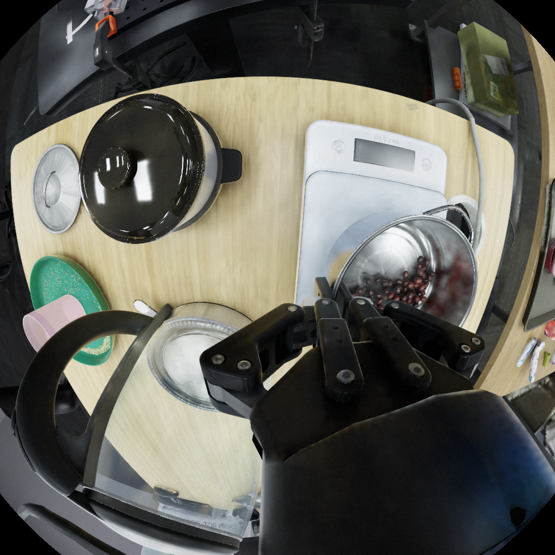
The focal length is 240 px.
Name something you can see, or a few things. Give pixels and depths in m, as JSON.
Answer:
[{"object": "black lid", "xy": [133, 184], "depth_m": 0.145}, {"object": "olive-green carton", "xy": [482, 99], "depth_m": 0.536}, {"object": "silver lid", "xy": [53, 196], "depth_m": 0.210}, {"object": "clear kettle", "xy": [162, 484], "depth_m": 0.090}]

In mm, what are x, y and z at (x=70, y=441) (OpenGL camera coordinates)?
(-131, -104, -87)

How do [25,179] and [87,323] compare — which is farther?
[25,179]

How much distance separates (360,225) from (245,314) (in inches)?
6.52

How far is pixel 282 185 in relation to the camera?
0.719 feet

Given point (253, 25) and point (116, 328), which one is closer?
point (116, 328)

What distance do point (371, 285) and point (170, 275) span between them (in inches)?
8.24

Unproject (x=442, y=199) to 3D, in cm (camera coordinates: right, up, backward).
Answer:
(16.4, 7.8, -19.3)

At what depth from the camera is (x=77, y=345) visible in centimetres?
13.9

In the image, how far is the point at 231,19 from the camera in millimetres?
639

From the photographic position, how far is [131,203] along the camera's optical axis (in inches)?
5.93

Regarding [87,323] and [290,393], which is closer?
[290,393]

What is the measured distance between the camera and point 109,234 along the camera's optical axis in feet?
0.551

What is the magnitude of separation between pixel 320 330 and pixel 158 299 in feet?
0.771

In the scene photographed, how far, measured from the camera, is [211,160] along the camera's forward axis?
17.3cm

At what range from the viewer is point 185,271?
0.253 meters

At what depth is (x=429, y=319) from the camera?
4.02 inches

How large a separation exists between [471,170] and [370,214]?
0.179 metres
